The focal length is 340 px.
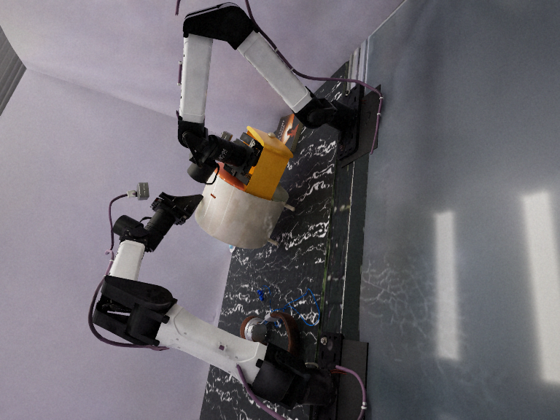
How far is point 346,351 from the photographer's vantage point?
632mm

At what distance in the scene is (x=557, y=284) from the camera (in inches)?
14.63

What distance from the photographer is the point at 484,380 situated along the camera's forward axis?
0.410 metres

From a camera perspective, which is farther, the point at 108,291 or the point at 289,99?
the point at 289,99

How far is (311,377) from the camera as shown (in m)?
0.611

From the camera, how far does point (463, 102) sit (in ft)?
1.835

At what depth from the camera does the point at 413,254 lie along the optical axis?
56.2 cm

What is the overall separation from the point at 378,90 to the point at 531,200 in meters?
0.465

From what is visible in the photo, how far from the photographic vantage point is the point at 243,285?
1197 mm

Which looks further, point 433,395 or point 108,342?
point 108,342

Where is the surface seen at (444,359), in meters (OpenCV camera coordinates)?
(0.226, 0.206, 0.462)

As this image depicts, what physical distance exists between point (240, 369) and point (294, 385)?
107 mm

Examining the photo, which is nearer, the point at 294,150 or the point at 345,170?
the point at 345,170

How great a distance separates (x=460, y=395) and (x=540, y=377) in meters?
0.102

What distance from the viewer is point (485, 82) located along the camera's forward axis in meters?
0.531

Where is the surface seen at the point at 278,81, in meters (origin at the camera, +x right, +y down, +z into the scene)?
(-0.002, -0.284, 0.740)

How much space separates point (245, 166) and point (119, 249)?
0.360 meters
